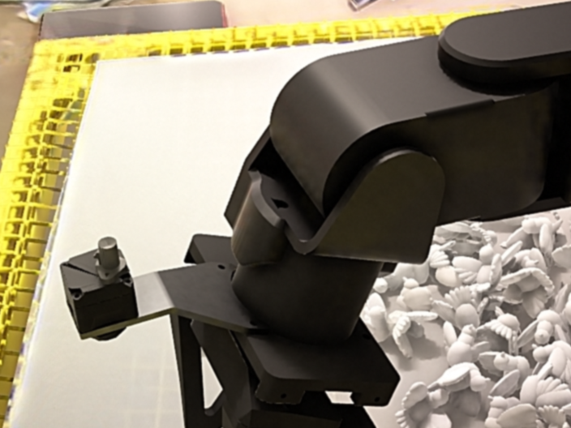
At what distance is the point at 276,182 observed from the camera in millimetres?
554

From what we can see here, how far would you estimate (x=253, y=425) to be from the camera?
53.3cm

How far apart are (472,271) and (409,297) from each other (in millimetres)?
39

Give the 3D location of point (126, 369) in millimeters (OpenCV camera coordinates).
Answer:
(-88, 86, 725)

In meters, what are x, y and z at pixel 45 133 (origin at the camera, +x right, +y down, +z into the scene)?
(-0.167, -0.056, 0.907)

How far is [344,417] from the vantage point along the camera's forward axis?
56.6cm

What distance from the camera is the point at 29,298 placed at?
84.1cm

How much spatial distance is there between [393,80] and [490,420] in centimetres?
22.7

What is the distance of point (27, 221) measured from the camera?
82.5cm

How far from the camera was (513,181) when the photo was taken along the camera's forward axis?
21.28 inches

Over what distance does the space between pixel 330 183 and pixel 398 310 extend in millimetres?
245

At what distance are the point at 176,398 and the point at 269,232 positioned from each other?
0.21 meters

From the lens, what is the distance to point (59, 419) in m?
0.69

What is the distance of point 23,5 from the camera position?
1.15m

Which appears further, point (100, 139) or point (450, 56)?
point (100, 139)

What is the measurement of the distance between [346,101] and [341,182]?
0.109 feet

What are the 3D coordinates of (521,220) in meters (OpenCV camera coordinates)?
(0.145, 0.004, 0.815)

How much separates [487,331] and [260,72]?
0.32 m

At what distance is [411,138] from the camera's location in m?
0.51
